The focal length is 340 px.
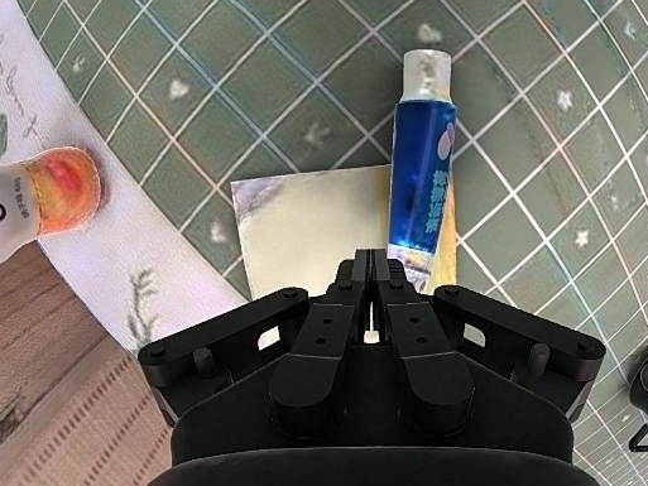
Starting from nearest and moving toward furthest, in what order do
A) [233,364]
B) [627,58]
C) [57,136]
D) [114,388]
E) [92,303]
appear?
1. [233,364]
2. [627,58]
3. [57,136]
4. [92,303]
5. [114,388]

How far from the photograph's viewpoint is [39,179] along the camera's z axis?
0.576 feet

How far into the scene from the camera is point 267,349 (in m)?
0.12

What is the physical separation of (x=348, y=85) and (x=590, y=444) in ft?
1.61

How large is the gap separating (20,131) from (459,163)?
40.4cm

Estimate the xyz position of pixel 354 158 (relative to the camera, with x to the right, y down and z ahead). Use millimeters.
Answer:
(19, -54, 210)

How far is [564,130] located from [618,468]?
1.803 feet

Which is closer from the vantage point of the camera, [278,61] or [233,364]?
[233,364]

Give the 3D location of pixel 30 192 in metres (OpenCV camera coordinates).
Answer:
(-0.196, -0.027, 0.167)

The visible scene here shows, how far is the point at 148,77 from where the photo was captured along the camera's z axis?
8.18 inches

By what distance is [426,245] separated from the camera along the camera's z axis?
0.19 meters

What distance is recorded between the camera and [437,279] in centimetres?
22.6

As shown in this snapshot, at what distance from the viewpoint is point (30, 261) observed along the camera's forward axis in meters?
0.49

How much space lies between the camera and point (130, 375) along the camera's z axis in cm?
40.6

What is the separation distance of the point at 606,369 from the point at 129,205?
1.530 ft

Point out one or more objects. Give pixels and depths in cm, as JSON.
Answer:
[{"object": "drink bottle", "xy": [4, 203], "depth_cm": 14.2}]

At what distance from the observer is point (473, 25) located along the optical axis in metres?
0.17

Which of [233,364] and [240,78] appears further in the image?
[240,78]
